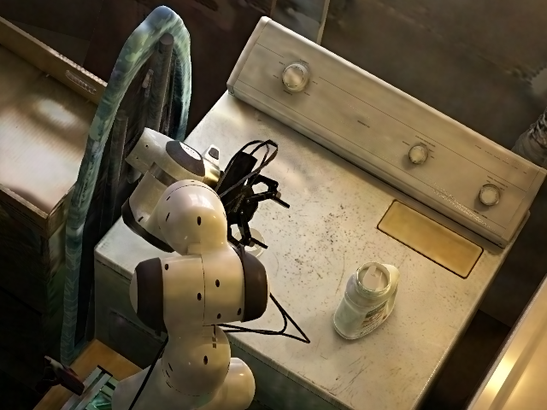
At what distance from the camera does the white detergent bottle seen at <379, 292> appear? (Unit: centimetres) Number only.
Answer:
240
Is the spot at <416, 325> in front of the spot at <92, 16>, as seen from the camera?
Answer:
yes
Work out how far the spot at <198, 4> is from the camera's viewpoint. (Unit: centimetres) Number only.
Answer:
317
Which of the spot at <23, 387> or the spot at <84, 221> is the shorter distance from the camera?
Answer:
spot at <84, 221>
What's the range from the camera to the yellowish rectangular panel seen at <436, 237>? (Unit: centimetres) Number only.
Answer:
270
Need the camera-distance difference: the spot at <335, 306> minus the spot at <223, 269>. (Unit: centimetres) Number only.
Answer:
69
How far apart are the yellowish rectangular panel seen at <436, 237> and the white detergent bottle seen at <379, 292> in real space, point to point? (Unit: centimetres) Number only.
Answer:
35
